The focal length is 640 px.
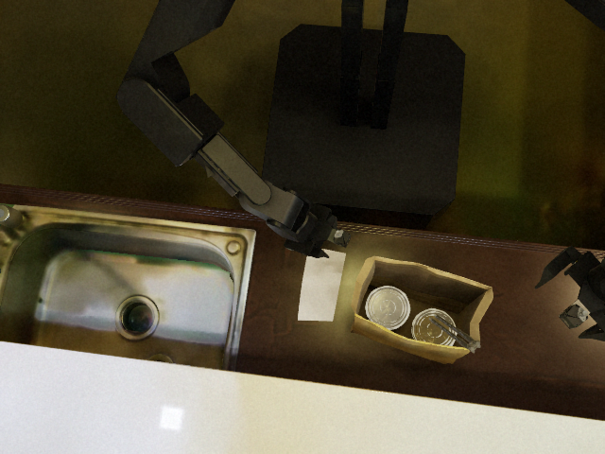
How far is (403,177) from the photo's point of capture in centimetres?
198.0

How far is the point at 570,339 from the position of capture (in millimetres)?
1340

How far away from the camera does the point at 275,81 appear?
2.072 metres

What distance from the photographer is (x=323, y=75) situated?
206.6 cm

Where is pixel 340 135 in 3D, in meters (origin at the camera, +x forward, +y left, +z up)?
(2.020, -0.122, 0.290)

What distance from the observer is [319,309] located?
4.530ft

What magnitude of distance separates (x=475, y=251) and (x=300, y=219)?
435 mm

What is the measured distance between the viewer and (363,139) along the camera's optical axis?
2013 mm

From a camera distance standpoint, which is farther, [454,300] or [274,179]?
[274,179]

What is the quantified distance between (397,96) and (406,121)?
8.8 centimetres

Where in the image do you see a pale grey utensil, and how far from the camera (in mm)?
(473, 346), 1050 mm

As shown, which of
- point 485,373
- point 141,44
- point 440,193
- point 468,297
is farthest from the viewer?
point 440,193

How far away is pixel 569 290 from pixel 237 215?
739 millimetres

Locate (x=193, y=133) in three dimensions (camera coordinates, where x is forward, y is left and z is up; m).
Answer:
(1.084, 0.186, 0.159)

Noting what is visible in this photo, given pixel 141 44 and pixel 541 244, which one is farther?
pixel 541 244

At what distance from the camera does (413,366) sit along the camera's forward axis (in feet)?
4.420

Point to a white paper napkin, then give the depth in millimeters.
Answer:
(314, 284), 1393 millimeters

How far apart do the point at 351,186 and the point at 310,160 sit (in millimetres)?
155

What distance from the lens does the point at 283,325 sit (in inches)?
54.39

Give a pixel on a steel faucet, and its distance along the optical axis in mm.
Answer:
(8, 217), 1416 mm
